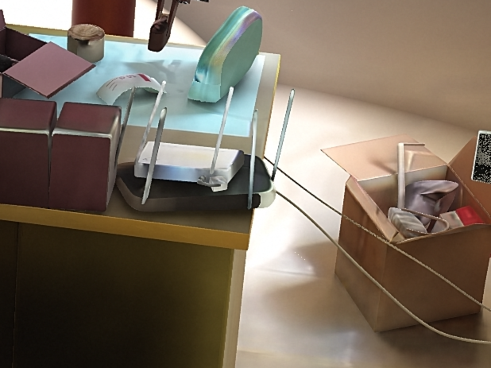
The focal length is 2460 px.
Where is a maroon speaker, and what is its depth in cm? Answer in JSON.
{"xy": [79, 171], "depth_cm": 394.6}
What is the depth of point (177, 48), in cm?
448.5
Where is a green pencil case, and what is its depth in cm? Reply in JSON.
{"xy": [234, 40], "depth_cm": 428.9}
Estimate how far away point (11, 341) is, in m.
4.154
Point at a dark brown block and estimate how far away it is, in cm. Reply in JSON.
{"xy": [161, 26], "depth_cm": 435.7}
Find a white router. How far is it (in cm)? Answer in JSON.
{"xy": [169, 168], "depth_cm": 397.7}
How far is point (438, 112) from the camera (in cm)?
584.2
